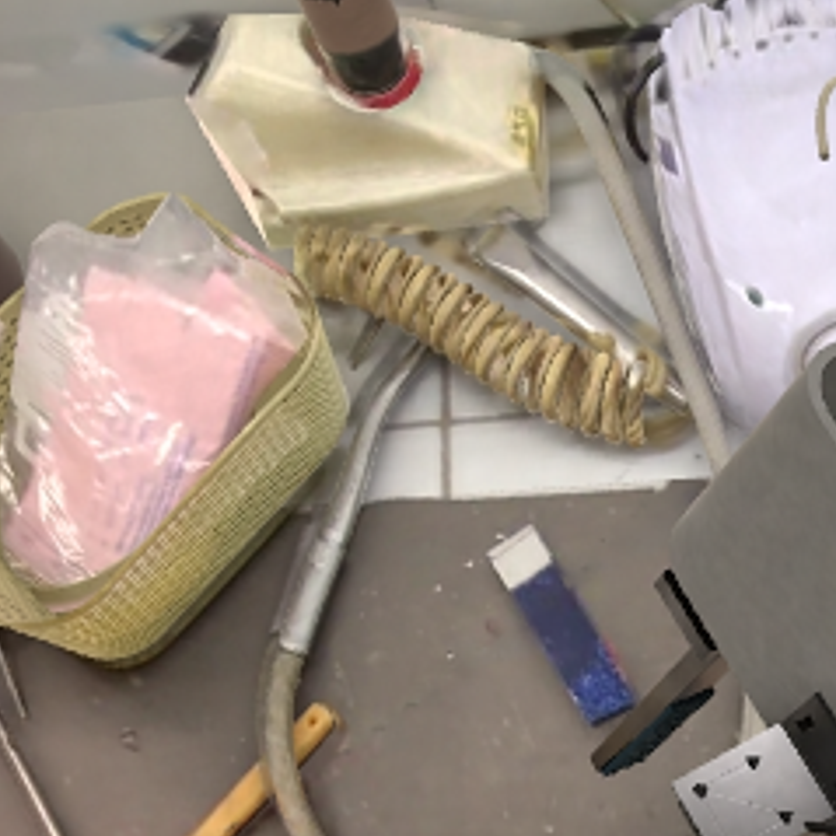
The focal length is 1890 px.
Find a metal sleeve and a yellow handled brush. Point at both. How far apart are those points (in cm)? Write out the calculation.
Metal sleeve: pixel (313, 596), depth ≈ 71.1 cm
Yellow handled brush: pixel (253, 781), depth ≈ 69.4 cm
Difference in the image plane ≈ 6.9 cm
Depth difference = 71.1 − 69.4 = 1.7 cm
Total distance = √(difference in the image plane² + depth difference²) = √(6.9² + 1.7²) = 7.1 cm
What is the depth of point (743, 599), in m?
0.506
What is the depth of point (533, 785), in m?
0.685
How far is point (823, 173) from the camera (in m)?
0.685
